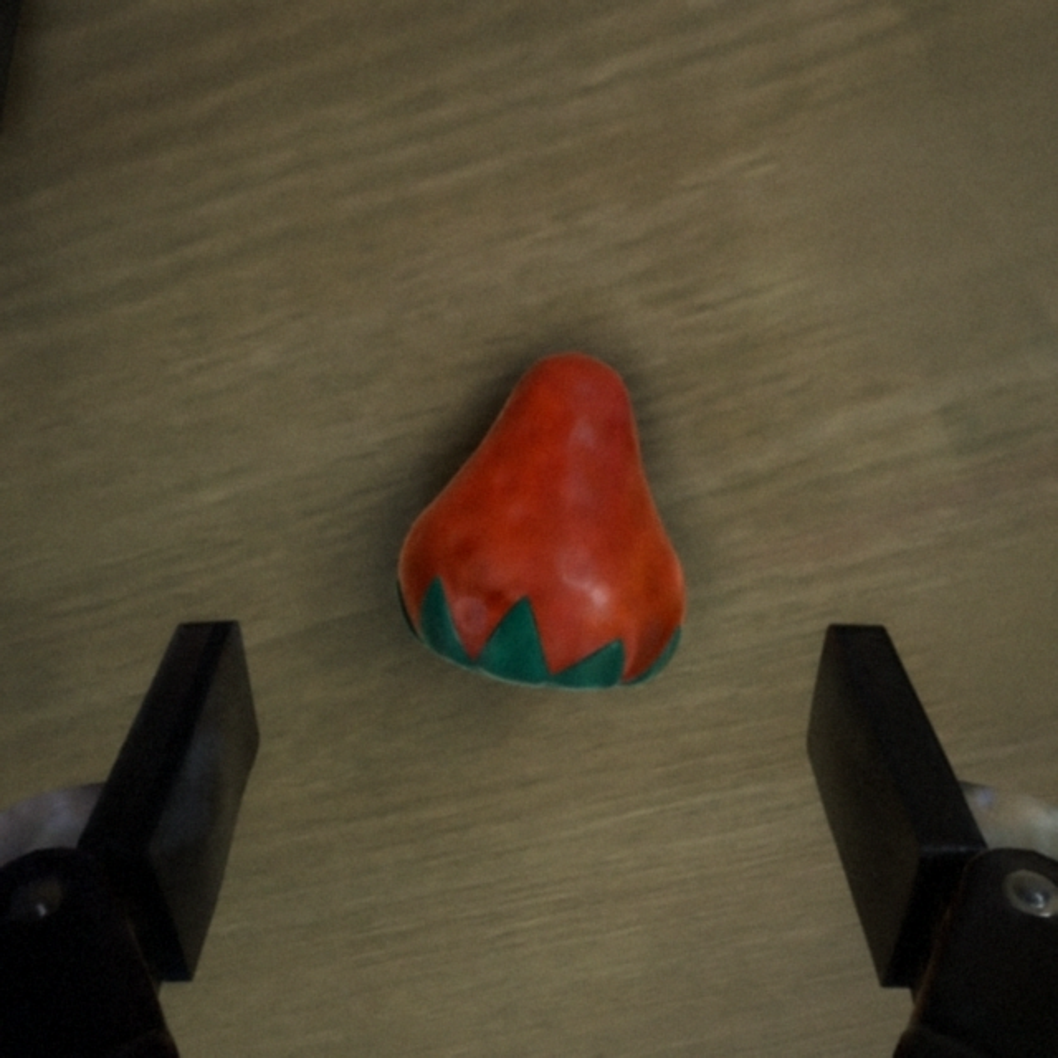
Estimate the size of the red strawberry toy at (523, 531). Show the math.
Physical size ≈ 4.2 cm
Endpoints: (491, 426), (571, 689)
Apparent size = √((571 − 491)² + (689 − 426)²) = 275 px
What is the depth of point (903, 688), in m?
0.120
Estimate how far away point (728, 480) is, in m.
0.183
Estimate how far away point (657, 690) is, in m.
0.207
